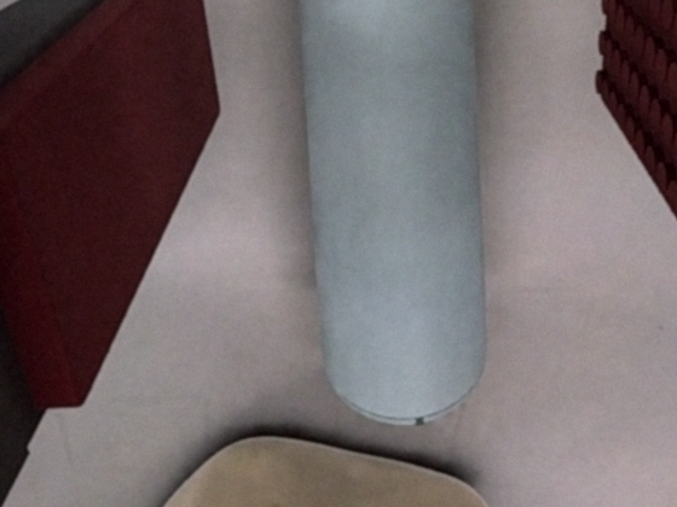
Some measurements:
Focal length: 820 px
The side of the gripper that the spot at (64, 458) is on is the left.
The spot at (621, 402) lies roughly 14 centimeters from the fingertips.
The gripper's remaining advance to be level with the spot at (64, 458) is 4 centimeters.
